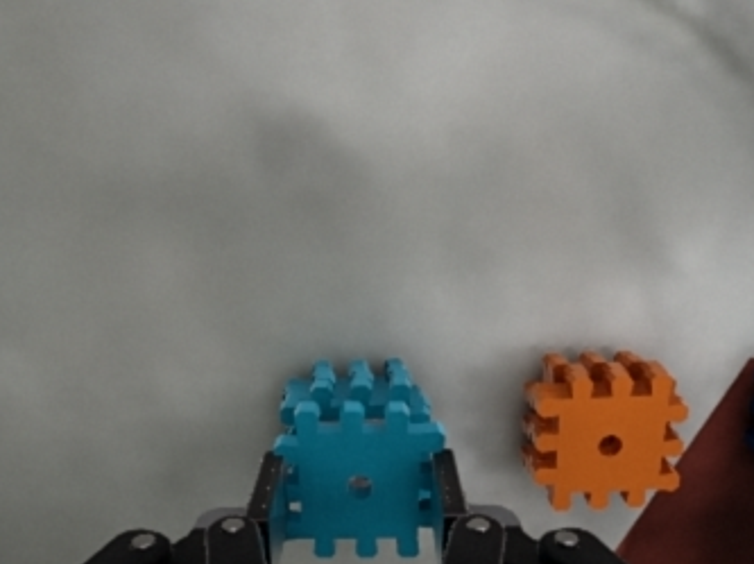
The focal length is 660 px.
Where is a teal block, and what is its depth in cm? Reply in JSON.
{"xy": [345, 451], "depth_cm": 18.6}
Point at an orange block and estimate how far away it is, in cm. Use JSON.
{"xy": [578, 417], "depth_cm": 21.2}
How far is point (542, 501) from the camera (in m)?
0.253
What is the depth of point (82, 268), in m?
0.220
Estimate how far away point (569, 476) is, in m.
0.220
